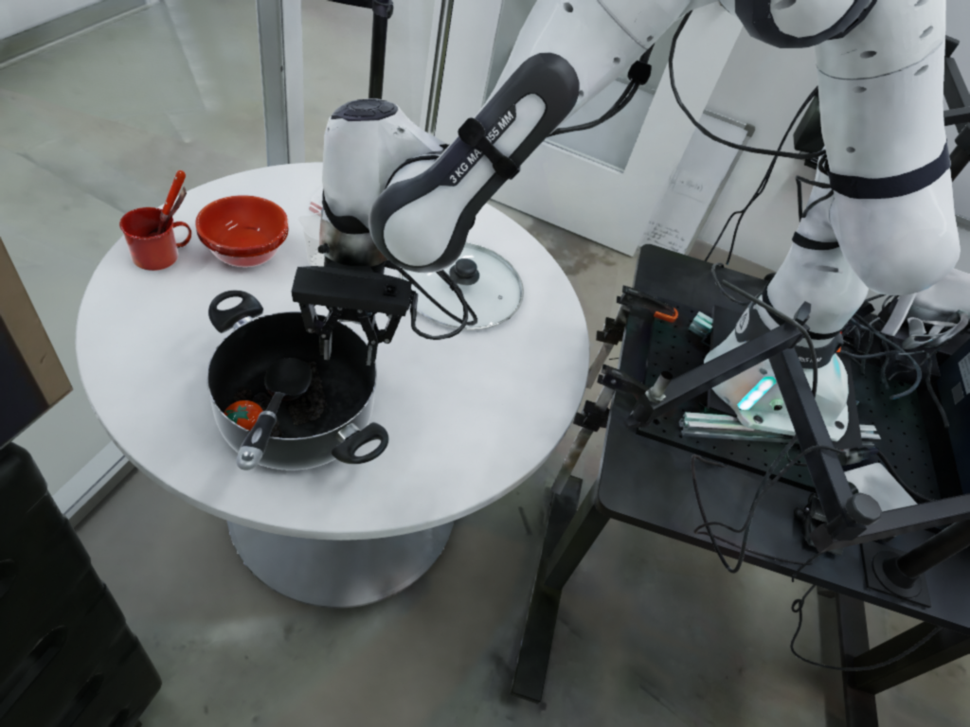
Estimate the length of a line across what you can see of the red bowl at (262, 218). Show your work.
True size ≈ 16.1 cm
Opposite edges: (195, 224), (287, 224)
Size in pixels = 287 - 195 = 92 px
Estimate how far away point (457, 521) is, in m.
1.819
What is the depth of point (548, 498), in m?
1.916
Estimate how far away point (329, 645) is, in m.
1.558
